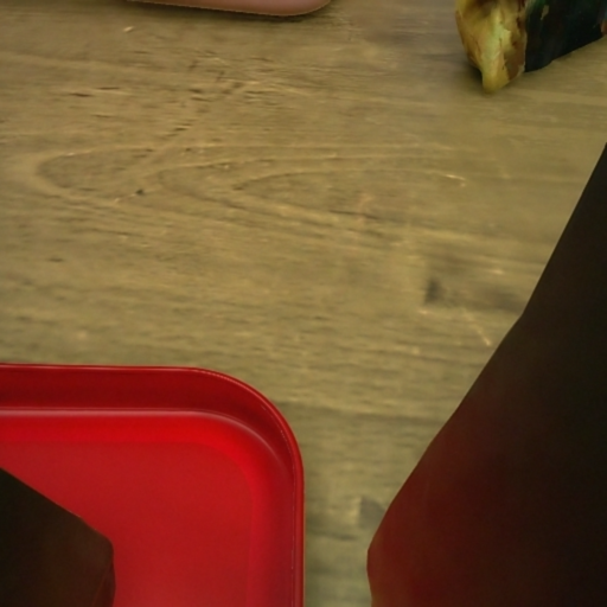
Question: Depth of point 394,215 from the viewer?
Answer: 17.6 cm

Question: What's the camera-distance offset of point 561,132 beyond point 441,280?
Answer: 3.9 cm

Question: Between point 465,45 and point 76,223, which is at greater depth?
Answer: point 465,45

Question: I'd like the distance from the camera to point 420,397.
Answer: 13.9 cm

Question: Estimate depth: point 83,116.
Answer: 20.9 cm

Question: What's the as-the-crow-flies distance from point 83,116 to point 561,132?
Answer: 14.2 cm

